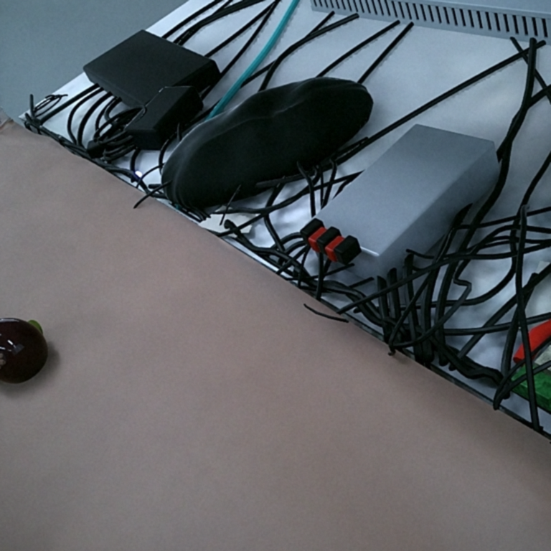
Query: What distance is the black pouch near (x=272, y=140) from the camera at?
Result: I'd estimate 81.8cm.
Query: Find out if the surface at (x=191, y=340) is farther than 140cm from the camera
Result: No
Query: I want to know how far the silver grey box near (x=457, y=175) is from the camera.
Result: The camera is 66.1cm from the silver grey box near (x=457, y=175).
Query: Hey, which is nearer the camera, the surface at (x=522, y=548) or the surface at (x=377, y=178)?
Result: It looks like the surface at (x=522, y=548) is nearer.
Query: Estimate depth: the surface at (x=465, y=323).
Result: Around 59.4cm.
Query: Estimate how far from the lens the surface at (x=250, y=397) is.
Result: The depth is 60.2cm.
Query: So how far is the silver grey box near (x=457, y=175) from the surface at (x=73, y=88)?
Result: Roughly 79.6cm in a straight line.
